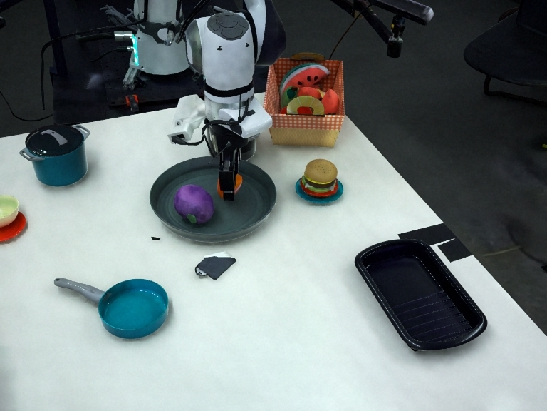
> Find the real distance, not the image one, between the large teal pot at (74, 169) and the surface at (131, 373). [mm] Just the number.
507
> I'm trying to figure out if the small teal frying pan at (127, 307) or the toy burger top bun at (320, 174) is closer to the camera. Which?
small teal frying pan
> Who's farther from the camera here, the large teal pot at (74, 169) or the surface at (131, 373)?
large teal pot at (74, 169)
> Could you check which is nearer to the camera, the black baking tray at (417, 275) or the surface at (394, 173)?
black baking tray at (417, 275)
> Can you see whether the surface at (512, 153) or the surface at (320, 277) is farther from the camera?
surface at (512, 153)
